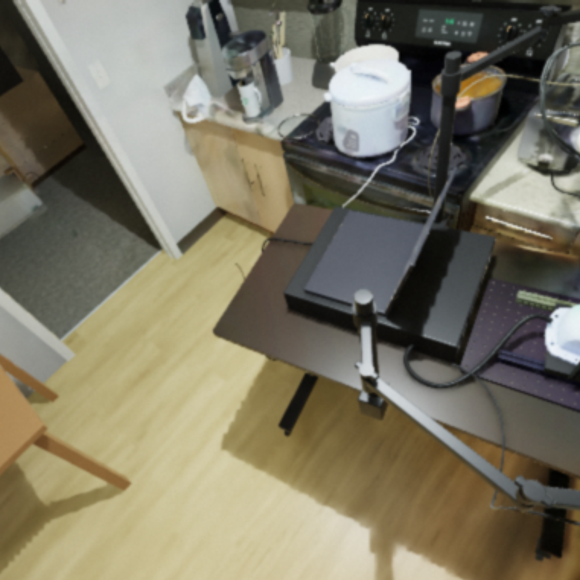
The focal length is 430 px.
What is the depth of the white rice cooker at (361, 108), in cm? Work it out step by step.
Physical size ≈ 25.7 cm
Opposite edges: (330, 108), (409, 108)
Size in the image = 409 - 330 = 79 px
Distance from the camera = focal length * physical size / size in the image = 430 * 25.7 / 79 = 139.9 cm
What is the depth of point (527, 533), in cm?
152.5
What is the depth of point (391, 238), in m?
1.237
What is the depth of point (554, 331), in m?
1.009
